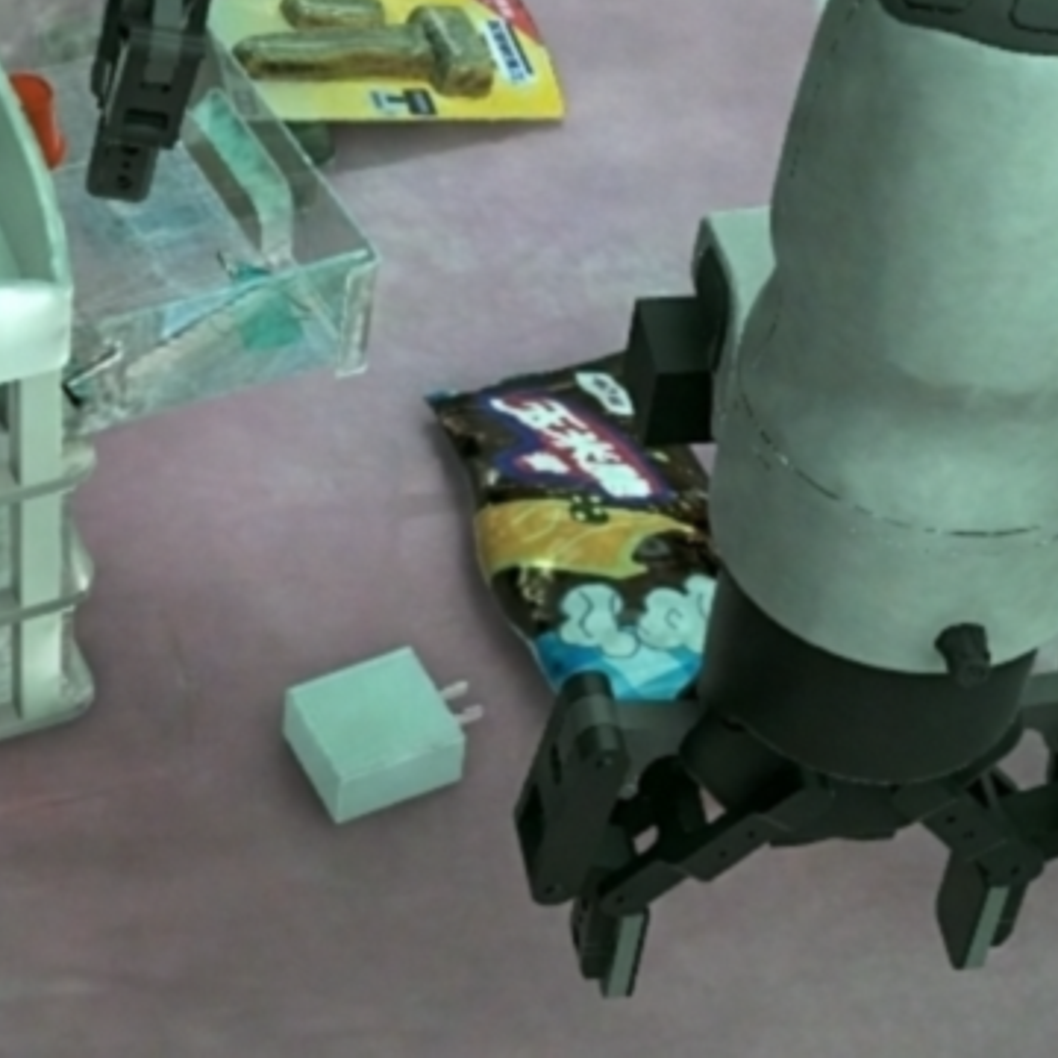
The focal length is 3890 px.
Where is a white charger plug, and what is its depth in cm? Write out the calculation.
Pixel: (357, 753)
Edge pixels: (299, 760), (446, 708)
Apparent size = sqrt((446 - 299)**2 + (760 - 708)**2) = 156 px
Physical size ~ 5.7 cm
Depth = focal length * physical size / apparent size = 3890 * 5.7 / 156 = 142.1 cm
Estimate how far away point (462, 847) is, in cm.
139.1
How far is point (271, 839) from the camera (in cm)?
138.8
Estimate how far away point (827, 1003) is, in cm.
135.2
